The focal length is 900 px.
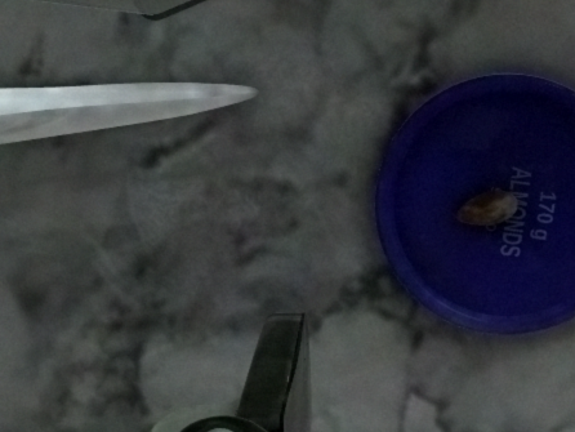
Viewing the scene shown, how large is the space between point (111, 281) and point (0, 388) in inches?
2.42

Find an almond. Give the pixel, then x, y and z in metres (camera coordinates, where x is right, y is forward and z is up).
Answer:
(489, 208), at (0.065, 0.285, 0.003)

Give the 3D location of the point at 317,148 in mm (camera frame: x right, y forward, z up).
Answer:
(11, 307, 23)

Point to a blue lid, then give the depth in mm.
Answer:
(527, 156), 288 mm

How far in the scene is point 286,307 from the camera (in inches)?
12.52

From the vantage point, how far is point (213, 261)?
0.321 metres

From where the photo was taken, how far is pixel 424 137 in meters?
0.294

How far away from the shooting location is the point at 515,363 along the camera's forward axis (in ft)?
0.993

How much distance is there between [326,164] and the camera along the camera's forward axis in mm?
307

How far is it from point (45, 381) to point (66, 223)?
0.060 m

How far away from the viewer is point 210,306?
32.4 centimetres

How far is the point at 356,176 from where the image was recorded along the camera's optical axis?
305mm

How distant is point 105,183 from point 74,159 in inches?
0.55

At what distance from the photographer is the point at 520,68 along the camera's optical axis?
288 millimetres

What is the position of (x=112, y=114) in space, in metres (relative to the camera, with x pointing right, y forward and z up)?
(-0.039, 0.211, 0.023)
